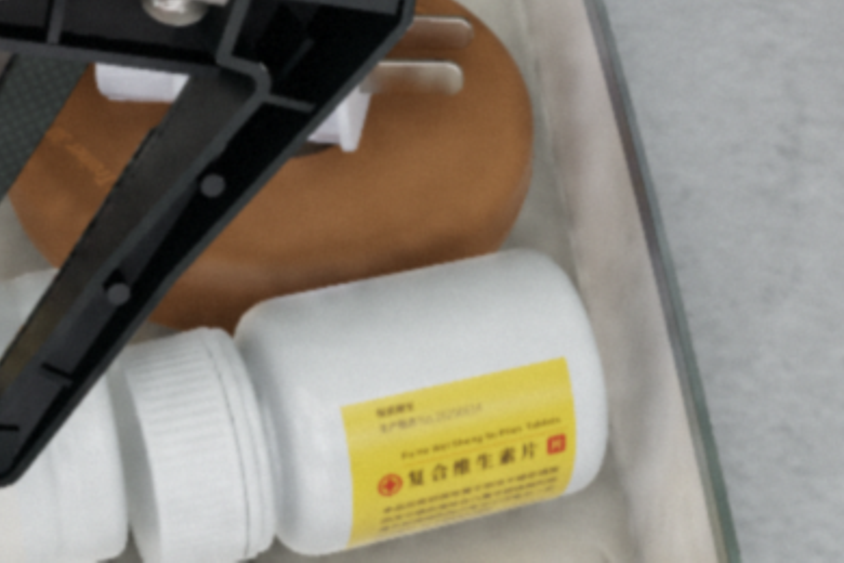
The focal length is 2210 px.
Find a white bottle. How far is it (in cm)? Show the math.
Pixel: (386, 360)
Endpoints: (251, 437), (599, 358)
Span in the image = √((599 − 251)² + (437 − 358)²) = 357 px
Real span ≈ 4.9 cm
Distance = focal length × real span / span in the image = 2210 × 4.9 / 357 = 30.3 cm
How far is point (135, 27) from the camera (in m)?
0.241
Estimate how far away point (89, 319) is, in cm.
25.8
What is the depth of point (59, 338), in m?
0.253
